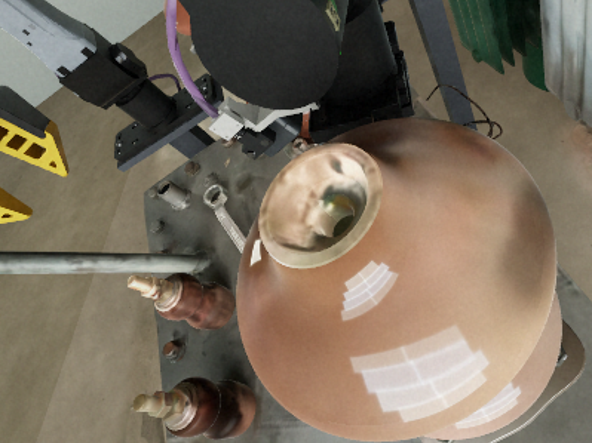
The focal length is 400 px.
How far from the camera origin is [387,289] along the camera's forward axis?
0.111 meters

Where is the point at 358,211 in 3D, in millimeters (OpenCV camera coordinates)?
(20, -3, 122)

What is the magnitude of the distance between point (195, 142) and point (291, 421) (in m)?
0.521

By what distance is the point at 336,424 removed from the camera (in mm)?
126

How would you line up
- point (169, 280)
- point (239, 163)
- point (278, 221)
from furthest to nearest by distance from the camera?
1. point (239, 163)
2. point (169, 280)
3. point (278, 221)

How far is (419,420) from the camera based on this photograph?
0.368 ft

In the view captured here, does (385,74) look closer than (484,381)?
No

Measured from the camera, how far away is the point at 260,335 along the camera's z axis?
144mm

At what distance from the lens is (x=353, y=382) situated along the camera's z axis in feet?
0.385

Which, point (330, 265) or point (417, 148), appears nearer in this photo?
point (330, 265)

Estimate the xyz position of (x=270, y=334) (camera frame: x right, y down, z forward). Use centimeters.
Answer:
(-0.8, 3.8, 13.8)

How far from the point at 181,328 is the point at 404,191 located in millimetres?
419

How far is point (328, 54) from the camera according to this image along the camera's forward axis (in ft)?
0.521

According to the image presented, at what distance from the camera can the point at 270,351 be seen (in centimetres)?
13.9

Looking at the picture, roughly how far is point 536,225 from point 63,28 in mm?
603

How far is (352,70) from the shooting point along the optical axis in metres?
0.242

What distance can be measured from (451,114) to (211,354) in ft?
2.157
